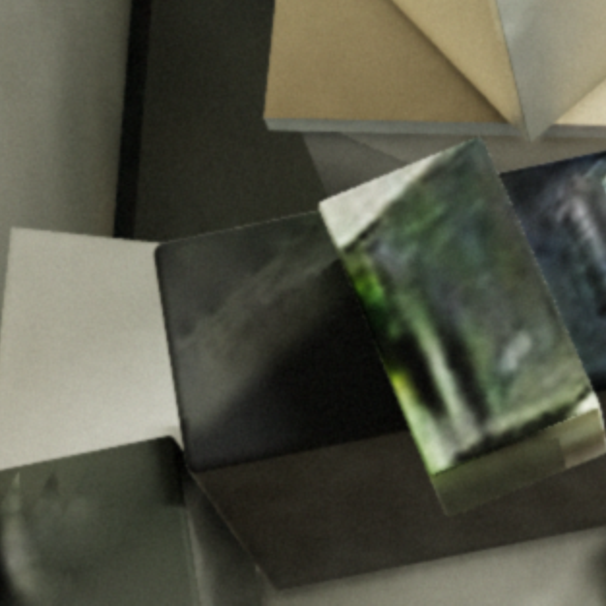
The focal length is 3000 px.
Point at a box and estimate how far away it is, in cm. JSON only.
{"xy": [508, 395], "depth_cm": 211.5}
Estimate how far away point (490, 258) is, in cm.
215.3
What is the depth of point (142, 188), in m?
3.581
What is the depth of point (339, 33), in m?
2.637
